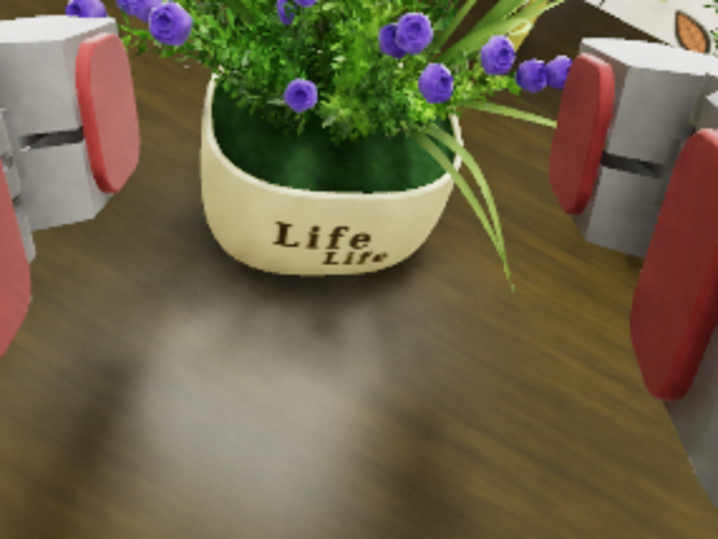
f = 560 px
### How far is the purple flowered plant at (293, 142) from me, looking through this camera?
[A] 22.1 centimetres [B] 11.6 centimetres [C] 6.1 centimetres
A

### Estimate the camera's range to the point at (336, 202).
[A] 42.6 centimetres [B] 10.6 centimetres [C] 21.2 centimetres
C

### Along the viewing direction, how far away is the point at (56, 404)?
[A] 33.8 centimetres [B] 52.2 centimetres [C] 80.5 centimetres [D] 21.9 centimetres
D

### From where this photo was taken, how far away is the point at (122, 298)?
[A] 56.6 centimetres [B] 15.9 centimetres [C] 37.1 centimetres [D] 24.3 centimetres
D

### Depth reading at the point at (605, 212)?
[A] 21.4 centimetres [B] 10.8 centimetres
B

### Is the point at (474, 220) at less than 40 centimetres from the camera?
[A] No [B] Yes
B

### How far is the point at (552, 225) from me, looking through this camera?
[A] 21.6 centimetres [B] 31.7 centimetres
B

